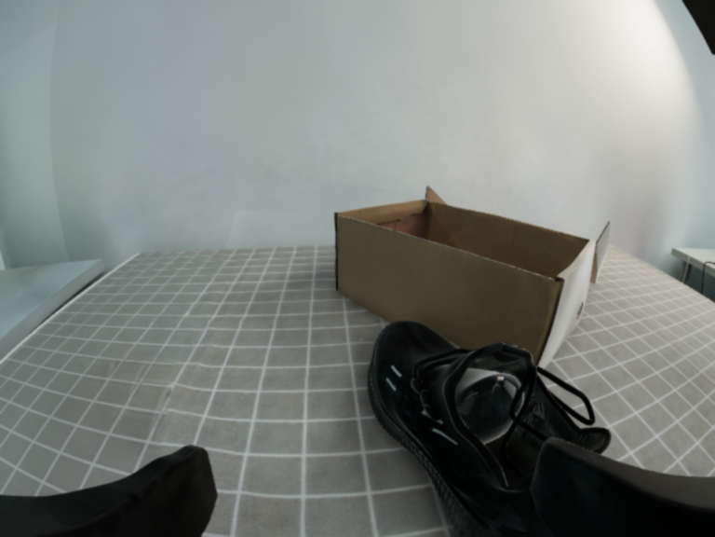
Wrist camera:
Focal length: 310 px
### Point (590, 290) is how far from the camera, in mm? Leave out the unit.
487

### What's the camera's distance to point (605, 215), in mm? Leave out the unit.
794

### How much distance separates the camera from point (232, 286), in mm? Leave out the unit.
512

